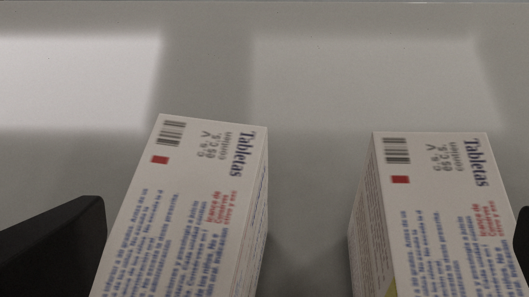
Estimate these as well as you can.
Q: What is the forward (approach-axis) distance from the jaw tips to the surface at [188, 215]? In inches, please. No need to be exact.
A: 2 in.
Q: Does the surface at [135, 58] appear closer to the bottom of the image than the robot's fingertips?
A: No.
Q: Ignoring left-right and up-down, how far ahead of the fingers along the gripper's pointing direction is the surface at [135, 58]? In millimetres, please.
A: 235 mm.
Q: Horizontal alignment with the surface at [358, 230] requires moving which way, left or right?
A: Right.
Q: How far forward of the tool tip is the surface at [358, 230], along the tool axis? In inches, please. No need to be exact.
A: 4 in.
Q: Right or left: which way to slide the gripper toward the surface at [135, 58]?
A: Left.
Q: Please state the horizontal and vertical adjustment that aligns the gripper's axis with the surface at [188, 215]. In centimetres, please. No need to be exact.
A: Left by 4 cm, down by 3 cm.
